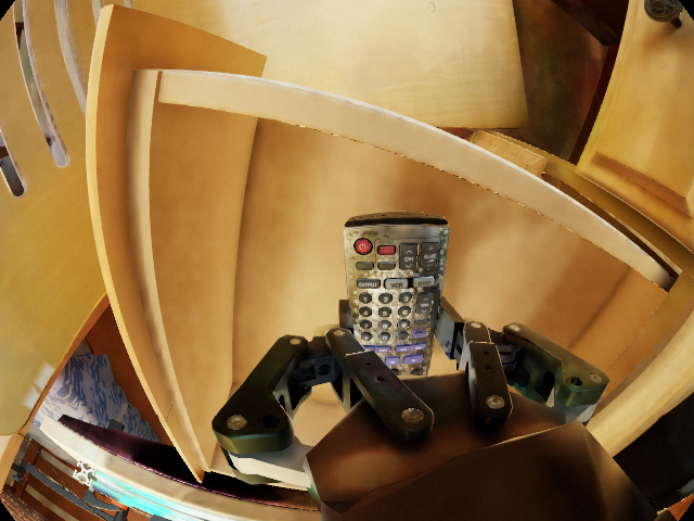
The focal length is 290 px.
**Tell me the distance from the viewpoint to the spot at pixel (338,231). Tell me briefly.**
The z-distance from the camera to the spot at pixel (338,231) is 205 mm.

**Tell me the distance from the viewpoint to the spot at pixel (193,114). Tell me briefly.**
The z-distance from the camera to the spot at pixel (193,114) is 80 mm.

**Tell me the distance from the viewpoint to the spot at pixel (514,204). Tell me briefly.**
The z-distance from the camera to the spot at pixel (514,204) is 190 mm.

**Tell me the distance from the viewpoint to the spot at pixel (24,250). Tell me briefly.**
The z-distance from the camera to the spot at pixel (24,250) is 100 mm.

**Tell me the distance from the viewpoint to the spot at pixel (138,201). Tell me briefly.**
The z-distance from the camera to the spot at pixel (138,201) is 69 mm.

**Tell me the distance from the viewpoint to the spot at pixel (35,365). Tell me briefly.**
The z-distance from the camera to the spot at pixel (35,365) is 95 mm.

